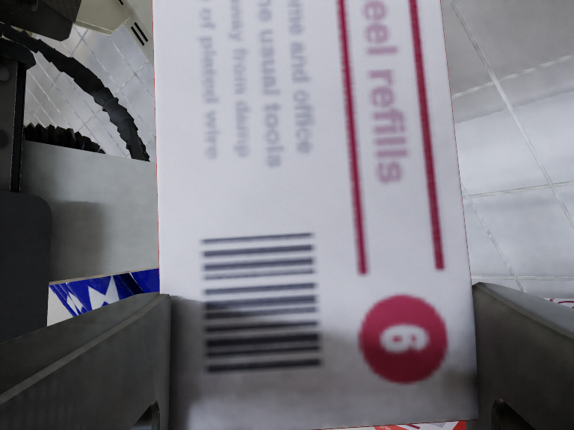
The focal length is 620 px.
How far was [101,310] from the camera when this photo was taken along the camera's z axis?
0.06 meters

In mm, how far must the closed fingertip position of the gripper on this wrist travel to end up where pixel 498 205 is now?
389

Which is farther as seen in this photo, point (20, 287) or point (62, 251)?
point (62, 251)

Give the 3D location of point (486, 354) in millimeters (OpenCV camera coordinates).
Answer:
(21, 15, 66)

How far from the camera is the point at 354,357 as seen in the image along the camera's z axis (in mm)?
70

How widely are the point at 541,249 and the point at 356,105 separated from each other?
39.9cm

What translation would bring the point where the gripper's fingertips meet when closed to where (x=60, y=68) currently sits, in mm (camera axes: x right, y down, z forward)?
(-117, -88, 230)

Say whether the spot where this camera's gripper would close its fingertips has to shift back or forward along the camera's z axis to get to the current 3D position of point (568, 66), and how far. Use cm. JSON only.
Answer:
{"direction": "forward", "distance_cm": 25.8}

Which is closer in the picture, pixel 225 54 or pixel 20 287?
pixel 225 54

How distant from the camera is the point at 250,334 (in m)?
0.07

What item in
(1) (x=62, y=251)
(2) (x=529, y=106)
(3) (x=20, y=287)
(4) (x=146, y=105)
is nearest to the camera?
(3) (x=20, y=287)

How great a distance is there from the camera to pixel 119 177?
20.5 cm

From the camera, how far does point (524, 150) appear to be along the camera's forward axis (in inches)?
15.41

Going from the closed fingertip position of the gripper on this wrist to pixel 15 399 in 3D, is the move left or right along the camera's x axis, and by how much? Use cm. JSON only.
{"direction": "left", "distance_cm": 1.9}

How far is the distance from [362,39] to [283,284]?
1.25 inches

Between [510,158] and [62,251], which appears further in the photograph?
[510,158]

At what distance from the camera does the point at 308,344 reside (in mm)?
71

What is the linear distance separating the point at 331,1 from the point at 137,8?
447 mm

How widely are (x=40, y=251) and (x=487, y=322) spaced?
0.14 m

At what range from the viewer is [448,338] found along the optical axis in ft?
0.23

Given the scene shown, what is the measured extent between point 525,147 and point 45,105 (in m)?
0.92

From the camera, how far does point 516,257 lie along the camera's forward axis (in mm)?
456

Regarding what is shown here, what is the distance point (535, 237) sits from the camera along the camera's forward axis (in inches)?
16.94

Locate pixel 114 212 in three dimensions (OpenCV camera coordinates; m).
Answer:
(-0.057, -0.001, 0.203)

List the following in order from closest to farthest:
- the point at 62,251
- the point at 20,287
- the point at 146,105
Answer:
the point at 20,287
the point at 62,251
the point at 146,105

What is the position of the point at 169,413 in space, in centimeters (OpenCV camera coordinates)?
(-1.3, 2.2, 6.9)

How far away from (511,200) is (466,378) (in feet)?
1.25
